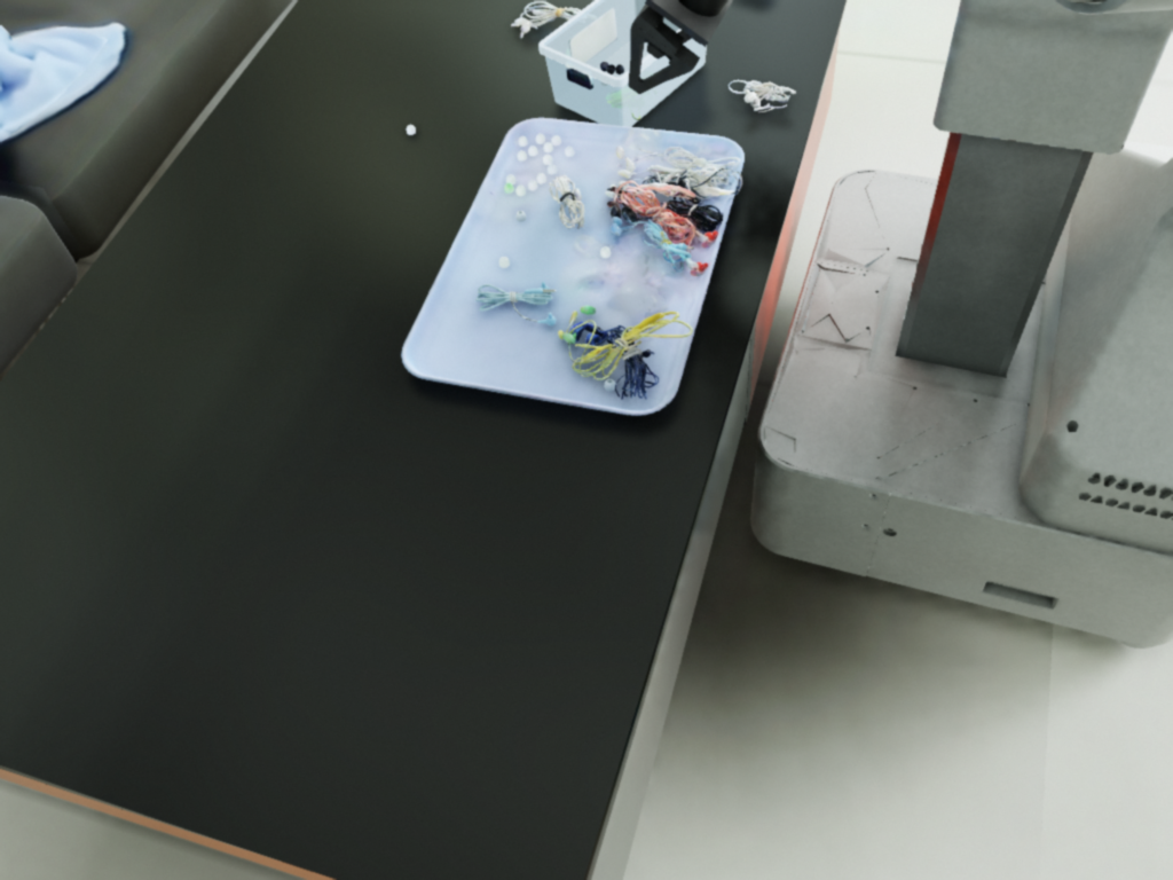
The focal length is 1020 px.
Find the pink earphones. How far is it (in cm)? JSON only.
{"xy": [672, 218], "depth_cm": 100.5}
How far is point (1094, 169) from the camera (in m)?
1.133
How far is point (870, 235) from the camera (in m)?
1.287
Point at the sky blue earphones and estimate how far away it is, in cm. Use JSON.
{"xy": [659, 229], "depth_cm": 99.9}
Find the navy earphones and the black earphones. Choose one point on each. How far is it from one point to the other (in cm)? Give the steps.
Navy earphones: at (635, 360), depth ≈ 89.7 cm
Black earphones: at (705, 226), depth ≈ 102.1 cm
Offset across the image ≈ 16.2 cm
Depth offset = 102.1 − 89.7 = 12.4 cm
Distance = √(offset across the image² + depth offset²) = √(16.2² + 12.4²) = 20.4 cm
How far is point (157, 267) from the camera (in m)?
1.070
